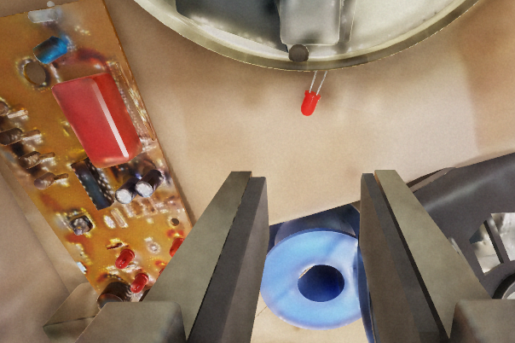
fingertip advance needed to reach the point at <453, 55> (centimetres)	6.5
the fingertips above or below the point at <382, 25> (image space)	below
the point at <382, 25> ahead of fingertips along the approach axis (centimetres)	6.1
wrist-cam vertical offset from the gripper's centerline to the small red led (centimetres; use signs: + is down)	-1.1
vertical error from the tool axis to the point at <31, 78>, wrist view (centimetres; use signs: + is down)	-1.7
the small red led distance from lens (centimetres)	12.7
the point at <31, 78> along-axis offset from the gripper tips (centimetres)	6.3
